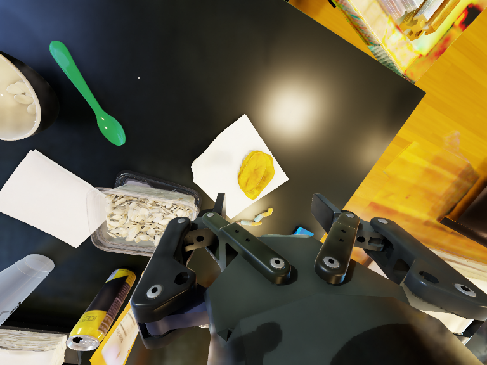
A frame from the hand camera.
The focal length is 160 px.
fingertip distance (the green plastic spoon at column 60, row 51)	35.9 centimeters
the small bowl at column 45, row 98 approach depth from fingertips	9.6 centimeters
sideways move to the white napkin at column 59, row 211	left 40.9 centimeters
